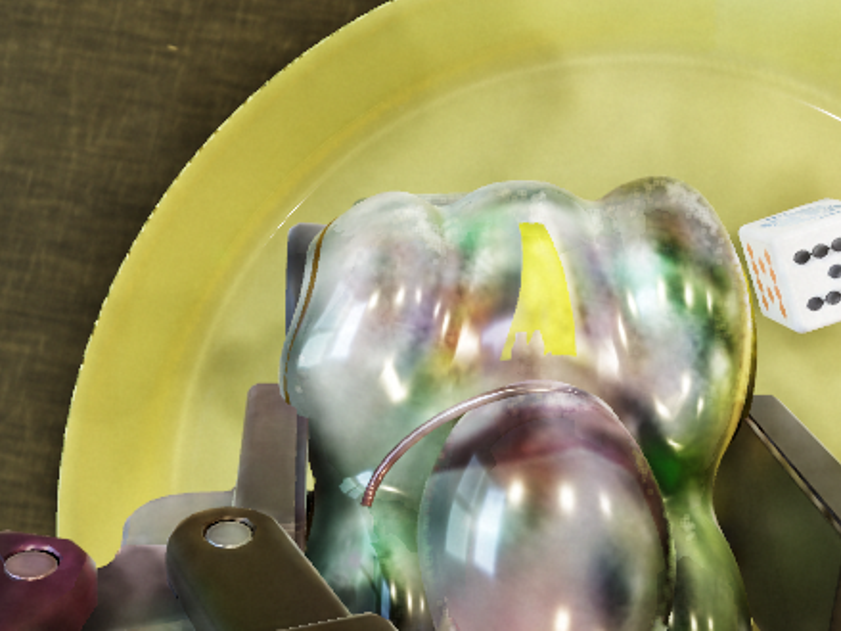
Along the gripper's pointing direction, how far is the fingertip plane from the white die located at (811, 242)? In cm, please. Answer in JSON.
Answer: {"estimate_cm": 3.2}
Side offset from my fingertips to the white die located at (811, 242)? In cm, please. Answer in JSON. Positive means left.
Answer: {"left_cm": -5.1}
